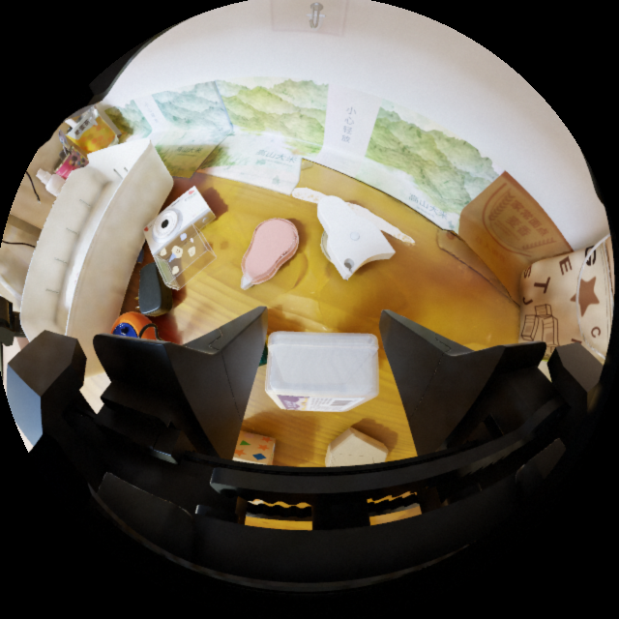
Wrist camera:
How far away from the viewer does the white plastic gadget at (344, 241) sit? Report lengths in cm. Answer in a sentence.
Looking through the camera, the white plastic gadget at (344, 241) is about 19.4 cm away.
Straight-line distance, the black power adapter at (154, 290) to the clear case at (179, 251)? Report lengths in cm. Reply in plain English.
Straight-line distance, the black power adapter at (154, 290) to the clear case at (179, 251): 5.3 cm.
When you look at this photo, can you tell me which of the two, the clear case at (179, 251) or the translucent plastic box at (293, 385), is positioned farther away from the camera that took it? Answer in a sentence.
Comparing the translucent plastic box at (293, 385) and the clear case at (179, 251), the more distant object is the clear case.
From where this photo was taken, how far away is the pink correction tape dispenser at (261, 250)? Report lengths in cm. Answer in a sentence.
The z-distance from the camera to the pink correction tape dispenser at (261, 250) is 21.3 cm.
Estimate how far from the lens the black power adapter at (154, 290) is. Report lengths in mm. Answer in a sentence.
The distance from the camera to the black power adapter at (154, 290) is 199 mm.
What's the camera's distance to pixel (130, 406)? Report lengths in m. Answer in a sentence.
The depth of pixel (130, 406) is 0.035 m.
